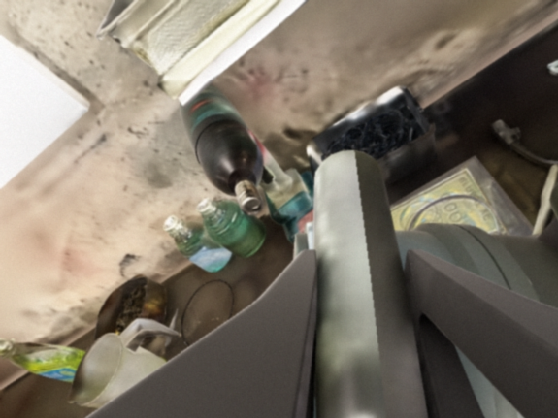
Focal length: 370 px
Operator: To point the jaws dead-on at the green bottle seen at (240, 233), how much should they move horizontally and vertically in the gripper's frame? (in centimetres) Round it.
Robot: 11 cm left, then 21 cm down.
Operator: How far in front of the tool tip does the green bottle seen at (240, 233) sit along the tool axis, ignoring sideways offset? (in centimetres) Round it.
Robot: 38 cm.
